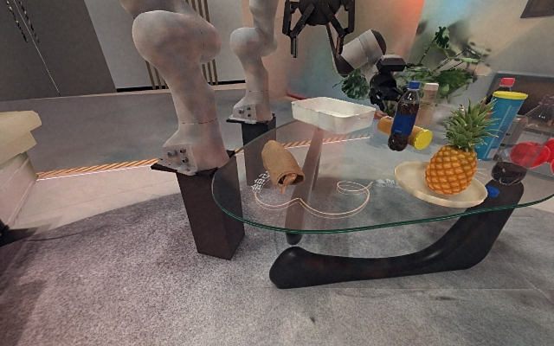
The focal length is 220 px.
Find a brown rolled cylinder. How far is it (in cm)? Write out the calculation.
Location: (284, 169)
Edge pixels: (267, 172), (294, 156)
Span in pixels = √((294 - 267)² + (172 - 156)²) = 31 px
Real span ≈ 8.6 cm
Distance from the camera = focal length · real span / span in pixels = 220 · 8.6 / 31 = 61.0 cm
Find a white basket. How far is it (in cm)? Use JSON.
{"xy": [342, 112], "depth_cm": 114.6}
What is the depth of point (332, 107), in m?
1.190
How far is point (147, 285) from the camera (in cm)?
74.1
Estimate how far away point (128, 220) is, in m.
1.022
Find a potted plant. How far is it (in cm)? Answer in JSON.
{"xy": [445, 80], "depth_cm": 154.7}
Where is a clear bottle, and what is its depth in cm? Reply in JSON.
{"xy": [505, 170], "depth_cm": 56.4}
